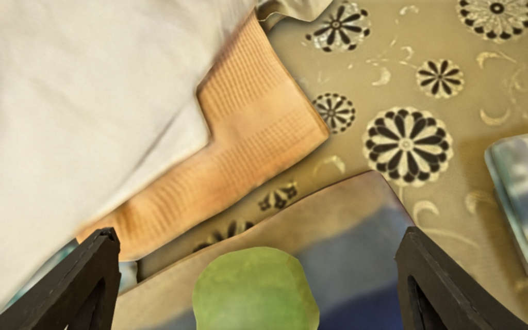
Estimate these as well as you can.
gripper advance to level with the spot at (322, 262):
2.5 in.
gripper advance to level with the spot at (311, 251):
2.7 in.
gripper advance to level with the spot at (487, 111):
7.1 in.
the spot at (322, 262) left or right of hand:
Right.
